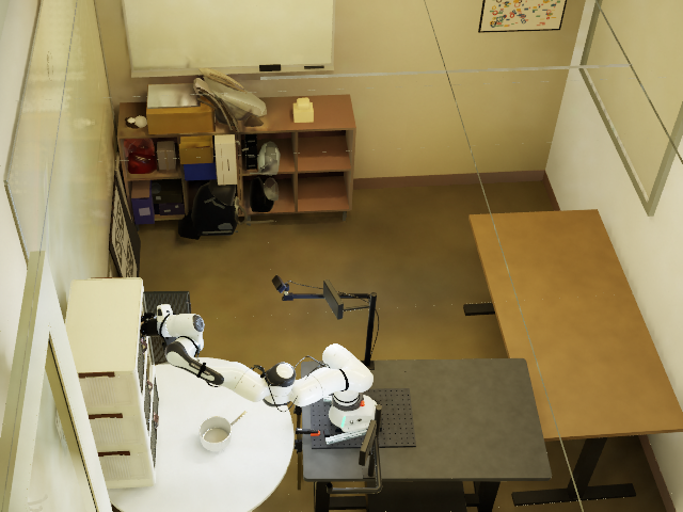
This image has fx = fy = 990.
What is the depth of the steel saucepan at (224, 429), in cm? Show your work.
Actual size: about 13.6 cm
Edges: (222, 417), (227, 446)
Size in the image = sqrt((227 - 222)^2 + (446 - 417)^2) = 29 px
Distance = focal length * actual size / size in the image = 990 * 13.6 / 29 = 464.3 cm
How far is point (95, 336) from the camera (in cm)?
379.3
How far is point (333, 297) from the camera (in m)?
4.171
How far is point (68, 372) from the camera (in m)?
3.119
